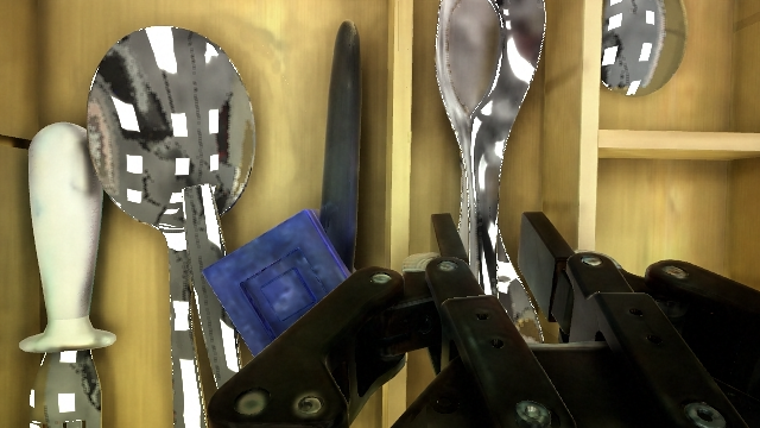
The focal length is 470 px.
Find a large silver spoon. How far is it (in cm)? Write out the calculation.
Pixel: (135, 127)
Endpoints: (171, 26), (171, 370)
Span in pixels = 370 - 26 = 344 px
Actual span ≈ 12.9 cm
Distance = focal length · actual span / span in pixels = 470 · 12.9 / 344 = 17.6 cm
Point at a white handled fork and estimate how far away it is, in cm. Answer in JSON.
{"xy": [51, 178], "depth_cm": 17.3}
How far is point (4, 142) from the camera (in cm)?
16.9
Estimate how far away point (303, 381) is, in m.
0.09
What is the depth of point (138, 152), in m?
0.18
